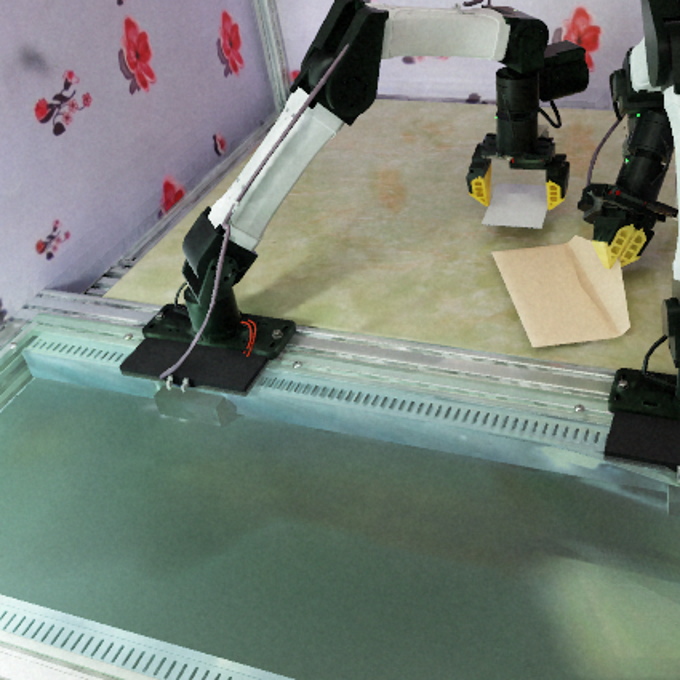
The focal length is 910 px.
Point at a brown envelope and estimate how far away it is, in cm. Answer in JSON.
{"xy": [562, 312], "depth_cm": 113.6}
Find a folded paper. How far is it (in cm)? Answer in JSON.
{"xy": [504, 204], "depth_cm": 132.0}
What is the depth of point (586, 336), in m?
1.097
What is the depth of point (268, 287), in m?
1.273
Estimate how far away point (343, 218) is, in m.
1.406
